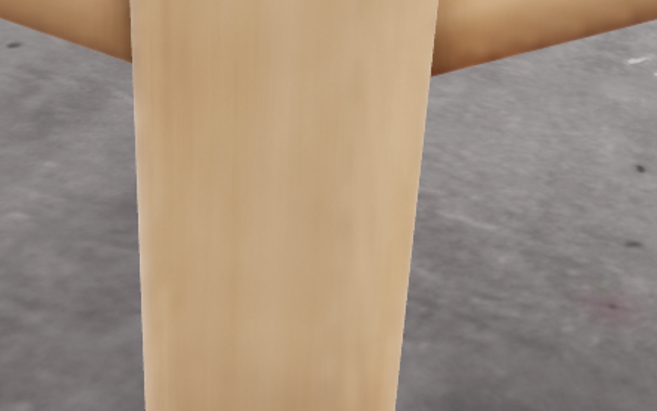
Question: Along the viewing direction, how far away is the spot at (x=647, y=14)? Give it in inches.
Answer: 3.5 inches

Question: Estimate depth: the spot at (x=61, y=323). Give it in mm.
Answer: 289 millimeters

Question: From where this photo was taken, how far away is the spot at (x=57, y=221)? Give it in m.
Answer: 0.333 meters

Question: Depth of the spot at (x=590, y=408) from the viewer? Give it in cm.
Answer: 27.0 centimeters

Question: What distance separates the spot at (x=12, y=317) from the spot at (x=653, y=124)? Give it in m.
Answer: 0.251 meters

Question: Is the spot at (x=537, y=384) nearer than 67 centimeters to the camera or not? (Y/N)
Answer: Y

